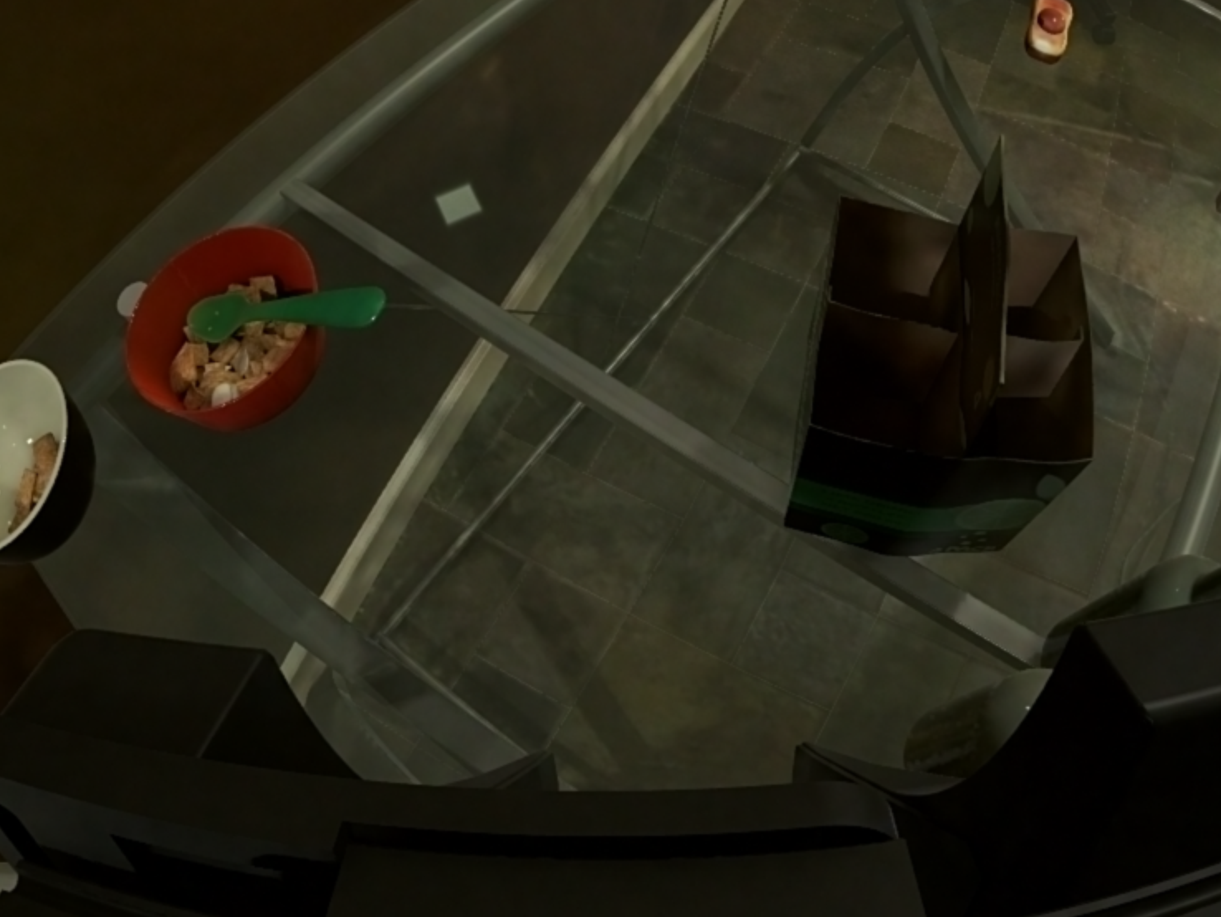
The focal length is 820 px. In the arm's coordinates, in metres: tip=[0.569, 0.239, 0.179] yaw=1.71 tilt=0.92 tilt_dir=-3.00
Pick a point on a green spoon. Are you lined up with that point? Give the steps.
Green spoon: at (232, 312)
Where the gripper would land, going straight down: (674, 780)
Offset right in the picture ≈ -0.245 m
Offset up in the picture ≈ 0.239 m
Picture right, in the arm's axes = (cos(yaw), sin(yaw)) = (cos(1.71), sin(1.71)) = (-0.139, 0.990)
Picture up, in the arm's axes = (-sin(yaw), cos(yaw)) = (-0.990, -0.139)
Move = offset right × picture right + offset up × picture up = -0.245 × (-0.139, 0.990) + 0.239 × (-0.990, -0.139) = (-0.203, -0.276) m
New position = tip + move = (0.569, 0.239) + (-0.203, -0.276) = (0.366, -0.037) m
Length of the move = √((-0.203)² + (-0.276)²) = 0.343 m
Lined up (within 0.02 m)? 0.343 ≥ 0.02, so no
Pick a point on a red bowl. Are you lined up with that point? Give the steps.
Red bowl: at (149, 336)
Where the gripper would land, going straight down: (674, 780)
Offset right in the picture ≈ -0.289 m
Offset up in the picture ≈ 0.216 m
Picture right, in the arm's axes = (cos(yaw), sin(yaw)) = (cos(1.71), sin(1.71)) = (-0.139, 0.990)
Picture up, in the arm's axes = (-sin(yaw), cos(yaw)) = (-0.990, -0.139)
Move = offset right × picture right + offset up × picture up = -0.289 × (-0.139, 0.990) + 0.216 × (-0.990, -0.139) = (-0.174, -0.316) m
New position = tip + move = (0.569, 0.239) + (-0.174, -0.316) = (0.395, -0.077) m
Length of the move = √((-0.174)² + (-0.316)²) = 0.361 m
Lined up (within 0.02 m)? 0.361 ≥ 0.02, so no
